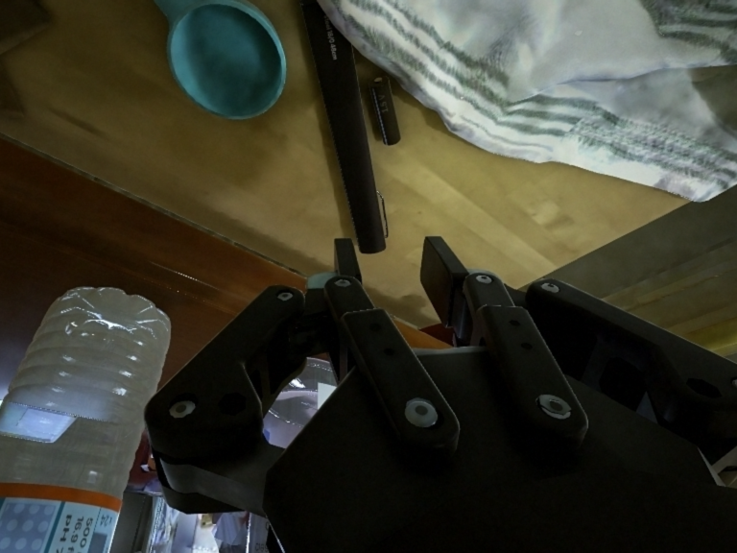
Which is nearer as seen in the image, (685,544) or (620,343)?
(685,544)

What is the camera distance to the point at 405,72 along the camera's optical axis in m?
0.26

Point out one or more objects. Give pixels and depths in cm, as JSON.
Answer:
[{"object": "battery", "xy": [391, 125], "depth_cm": 30.2}, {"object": "long black bar", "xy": [347, 122], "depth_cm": 29.4}, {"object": "teal measuring scoop", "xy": [210, 57], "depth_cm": 26.1}]

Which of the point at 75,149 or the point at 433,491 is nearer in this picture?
the point at 433,491

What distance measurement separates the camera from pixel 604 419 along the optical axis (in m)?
0.09

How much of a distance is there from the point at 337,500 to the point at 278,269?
20.1 centimetres

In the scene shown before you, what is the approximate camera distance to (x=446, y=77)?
0.28 metres

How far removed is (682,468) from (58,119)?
1.297 ft

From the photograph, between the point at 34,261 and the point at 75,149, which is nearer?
the point at 34,261

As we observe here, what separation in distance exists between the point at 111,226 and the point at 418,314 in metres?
0.41

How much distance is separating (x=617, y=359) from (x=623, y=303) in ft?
2.62

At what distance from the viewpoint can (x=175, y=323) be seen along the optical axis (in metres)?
0.23

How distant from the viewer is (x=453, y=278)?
139 millimetres

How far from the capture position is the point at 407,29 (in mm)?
246

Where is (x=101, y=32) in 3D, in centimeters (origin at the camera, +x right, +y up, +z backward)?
(-17.6, 16.0, -24.5)

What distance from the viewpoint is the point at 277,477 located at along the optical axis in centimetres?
6.9

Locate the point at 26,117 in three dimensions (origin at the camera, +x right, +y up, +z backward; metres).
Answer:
(-0.266, 0.124, -0.283)

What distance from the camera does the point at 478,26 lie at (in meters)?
0.27
